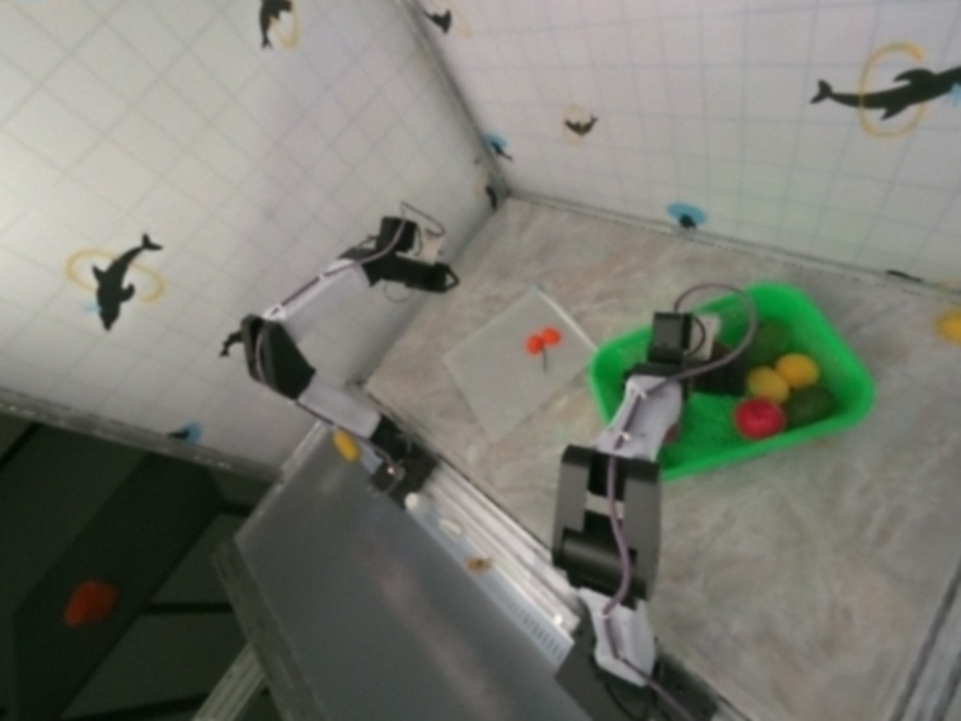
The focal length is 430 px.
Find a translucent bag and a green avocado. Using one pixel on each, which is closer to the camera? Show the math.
Translucent bag: pixel (518, 376), depth ≈ 97.6 cm
Green avocado: pixel (820, 400), depth ≈ 65.9 cm
Depths: 65.9 < 97.6
Closer to the camera: green avocado
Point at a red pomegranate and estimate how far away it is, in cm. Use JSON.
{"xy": [757, 426], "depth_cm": 67.2}
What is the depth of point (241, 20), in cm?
75.2
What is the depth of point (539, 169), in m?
1.161
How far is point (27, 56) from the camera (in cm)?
60.4
